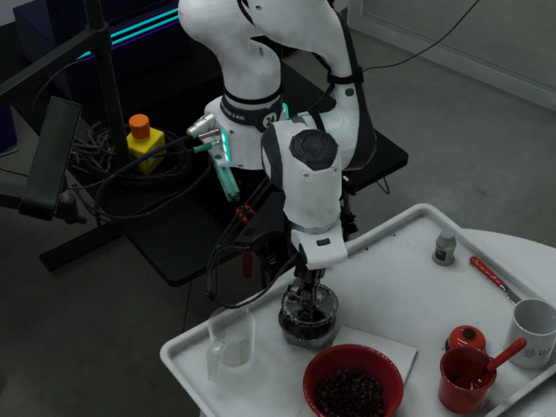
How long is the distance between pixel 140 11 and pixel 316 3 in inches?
34.26

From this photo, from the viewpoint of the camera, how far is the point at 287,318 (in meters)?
1.526

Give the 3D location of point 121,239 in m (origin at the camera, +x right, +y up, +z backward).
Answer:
(-0.509, -0.100, -2.713)

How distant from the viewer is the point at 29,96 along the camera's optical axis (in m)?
1.948

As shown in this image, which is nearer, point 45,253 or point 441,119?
point 45,253

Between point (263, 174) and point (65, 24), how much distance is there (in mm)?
563

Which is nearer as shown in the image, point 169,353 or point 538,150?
point 169,353

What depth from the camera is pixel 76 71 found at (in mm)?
1886

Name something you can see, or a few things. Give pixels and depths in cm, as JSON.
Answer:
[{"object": "red-handled knife", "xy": [484, 269], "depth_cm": 160.0}, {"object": "red handled utensil", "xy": [487, 369], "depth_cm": 134.8}, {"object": "red bowl", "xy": [368, 358], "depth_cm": 141.0}, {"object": "clear container", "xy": [229, 346], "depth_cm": 139.6}]

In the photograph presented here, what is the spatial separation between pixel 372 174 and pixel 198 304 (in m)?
0.958

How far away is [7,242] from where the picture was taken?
8.879 feet

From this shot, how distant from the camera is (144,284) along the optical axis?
2571 mm

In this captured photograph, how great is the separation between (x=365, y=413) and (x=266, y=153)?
1.507ft

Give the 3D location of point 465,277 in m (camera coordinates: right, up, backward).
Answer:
(0.359, -0.133, -1.600)

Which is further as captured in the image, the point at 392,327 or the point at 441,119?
the point at 441,119

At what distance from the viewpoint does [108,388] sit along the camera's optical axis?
229.4 centimetres

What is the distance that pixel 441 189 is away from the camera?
2874 millimetres

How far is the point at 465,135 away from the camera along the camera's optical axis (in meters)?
3.088
